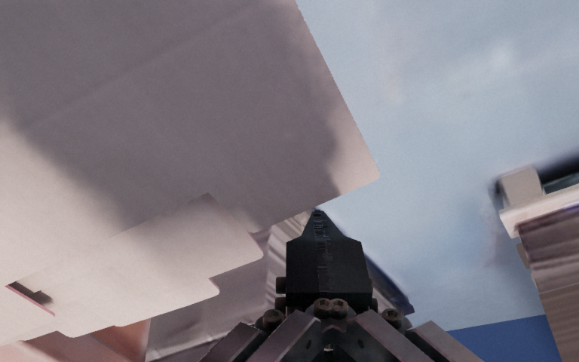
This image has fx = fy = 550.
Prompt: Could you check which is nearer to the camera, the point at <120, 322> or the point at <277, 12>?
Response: The point at <277, 12>

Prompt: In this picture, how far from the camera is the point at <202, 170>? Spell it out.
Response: Six inches

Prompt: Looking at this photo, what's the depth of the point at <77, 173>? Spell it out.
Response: Six inches

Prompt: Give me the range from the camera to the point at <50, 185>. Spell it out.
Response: Six inches

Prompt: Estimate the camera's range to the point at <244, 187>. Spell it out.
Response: Seven inches

